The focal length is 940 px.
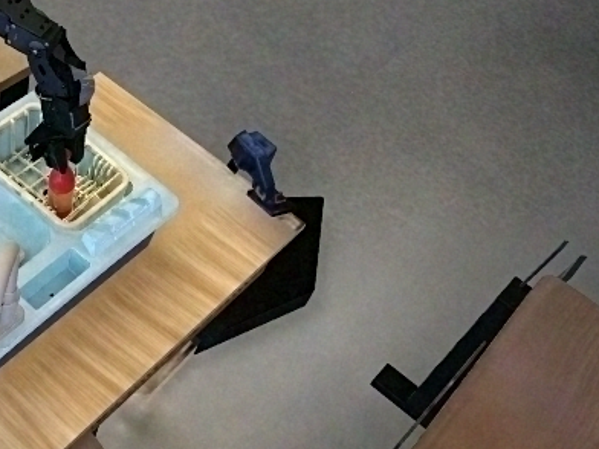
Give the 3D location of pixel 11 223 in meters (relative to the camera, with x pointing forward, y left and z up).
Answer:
(1.149, 0.361, 0.003)

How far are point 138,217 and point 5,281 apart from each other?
1.002ft

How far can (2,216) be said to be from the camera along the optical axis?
3.778 ft

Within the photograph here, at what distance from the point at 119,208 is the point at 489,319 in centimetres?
86.0

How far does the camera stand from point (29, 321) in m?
1.03

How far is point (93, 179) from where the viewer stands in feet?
3.99

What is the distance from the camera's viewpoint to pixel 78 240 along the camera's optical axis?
1.11 m

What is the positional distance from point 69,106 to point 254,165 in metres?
0.37

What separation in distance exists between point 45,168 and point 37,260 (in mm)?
199

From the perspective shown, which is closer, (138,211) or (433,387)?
(138,211)

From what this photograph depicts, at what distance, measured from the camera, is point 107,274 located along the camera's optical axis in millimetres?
1172

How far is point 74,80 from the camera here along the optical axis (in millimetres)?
995

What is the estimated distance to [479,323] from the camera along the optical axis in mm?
1789

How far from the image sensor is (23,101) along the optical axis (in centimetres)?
122.7

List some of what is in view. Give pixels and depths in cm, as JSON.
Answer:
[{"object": "blue clamp", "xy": [255, 148], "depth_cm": 131.2}, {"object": "gray faucet spout", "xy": [9, 252], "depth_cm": 88.3}, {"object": "yellow dish rack", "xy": [100, 200], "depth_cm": 115.5}]

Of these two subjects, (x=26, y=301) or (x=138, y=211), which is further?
(x=138, y=211)

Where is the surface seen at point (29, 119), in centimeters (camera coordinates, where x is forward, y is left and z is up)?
(122.7, 35.9, 14.3)
